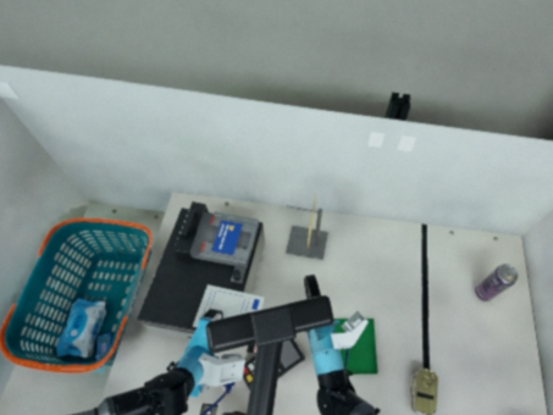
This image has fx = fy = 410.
Between the black box @ (188, 276) and the teal basket @ (116, 292), which is at greater depth? -> teal basket
Camera-to-surface at (228, 123) range? Use meters. Digits only. -> 0.98
For this image, is the camera closer to the surface at (119, 56) or not, when compared with the purple drink can @ (504, 280)? -> no
What's the distance between the black box @ (188, 276) and the teal basket @ (116, 292)? Use meters. Digits only. -> 0.39
